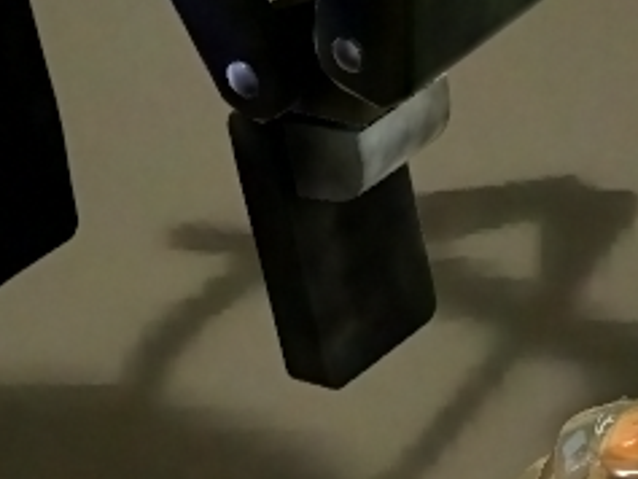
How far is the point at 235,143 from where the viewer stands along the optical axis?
557 mm

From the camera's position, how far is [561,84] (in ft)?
2.608

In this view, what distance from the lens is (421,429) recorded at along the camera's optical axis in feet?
2.384

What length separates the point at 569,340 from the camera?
743 millimetres

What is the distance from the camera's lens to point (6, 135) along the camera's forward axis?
1.991 ft

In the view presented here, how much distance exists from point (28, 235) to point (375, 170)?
78 mm

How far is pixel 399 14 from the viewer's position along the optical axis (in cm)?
52.4

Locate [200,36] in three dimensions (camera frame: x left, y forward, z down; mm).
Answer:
(14, 547, -23)

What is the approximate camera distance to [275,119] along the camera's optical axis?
1.813ft

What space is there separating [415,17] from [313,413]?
0.212 m

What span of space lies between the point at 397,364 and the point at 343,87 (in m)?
0.206

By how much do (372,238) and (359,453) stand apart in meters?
0.157

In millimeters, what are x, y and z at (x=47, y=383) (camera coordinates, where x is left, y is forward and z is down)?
(42, 735, 22)

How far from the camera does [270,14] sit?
0.543 m

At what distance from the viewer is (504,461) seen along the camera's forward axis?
2.364 feet

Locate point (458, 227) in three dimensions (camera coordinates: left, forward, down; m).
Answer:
(-0.023, 0.765, -0.002)
